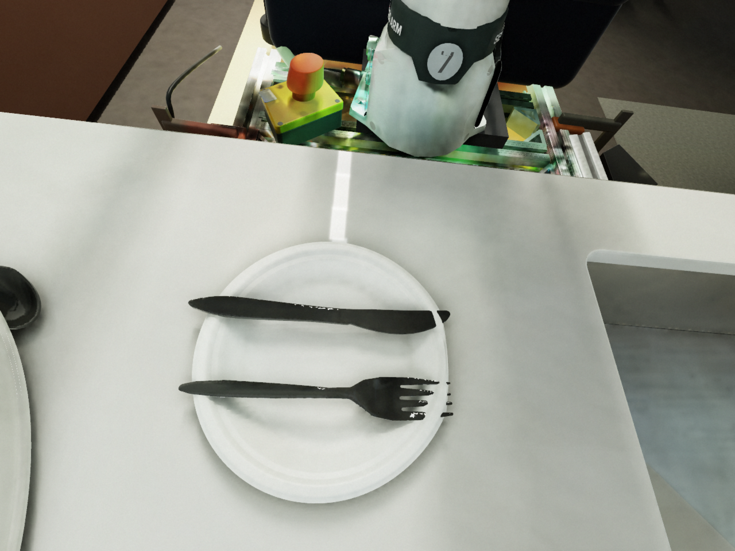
How much distance separates the camera from the black knife @ (237, 304)?
=> From where the picture was taken, the black knife @ (237, 304) is about 0.205 m away.
Camera-to-pixel (732, 243) range?
=> The z-distance from the camera to pixel (732, 243) is 0.293 m.
Estimate the distance between the camera and the black fork @ (371, 395).
=> The black fork @ (371, 395) has a depth from the camera of 0.192 m.
